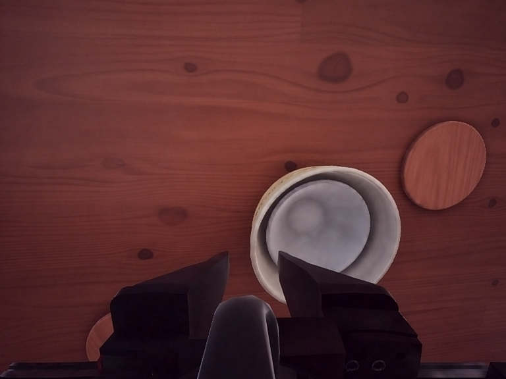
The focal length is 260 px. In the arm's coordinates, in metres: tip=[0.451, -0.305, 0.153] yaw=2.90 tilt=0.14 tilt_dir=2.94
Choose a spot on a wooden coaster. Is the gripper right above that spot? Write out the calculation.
Wooden coaster: pixel (443, 156)
Where the gripper would land: (241, 213)
Offset right in the picture ≈ 0.195 m
Offset up in the picture ≈ 0.051 m
Picture right, in the arm's axes = (cos(yaw), sin(yaw)) = (cos(2.90), sin(2.90)) = (-0.971, 0.239)
Picture up, in the arm's axes = (-sin(yaw), cos(yaw)) = (-0.239, -0.971)
Move = offset right × picture right + offset up × picture up = 0.195 × (-0.971, 0.239) + 0.051 × (-0.239, -0.971) = (-0.202, -0.003) m
New position = tip + move = (0.451, -0.305) + (-0.202, -0.003) = (0.249, -0.308) m
Distance to move = √((-0.202)² + (-0.003)²) = 0.202 m
Lined up (within 0.02 m)? 0.202 ≥ 0.02, so no
